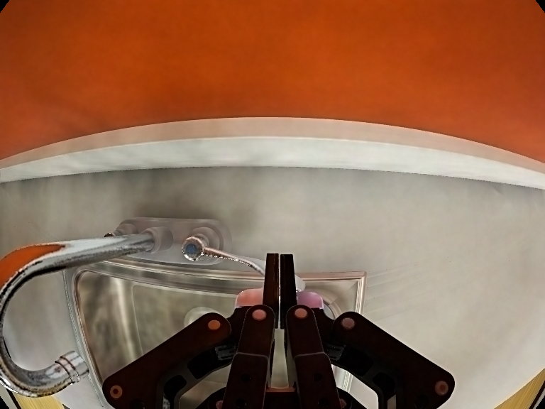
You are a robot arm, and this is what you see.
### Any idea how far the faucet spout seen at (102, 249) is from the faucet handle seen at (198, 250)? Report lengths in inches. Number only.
3.5

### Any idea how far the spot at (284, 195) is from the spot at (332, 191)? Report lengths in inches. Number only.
2.3

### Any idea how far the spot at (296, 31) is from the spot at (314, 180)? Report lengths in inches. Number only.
7.8

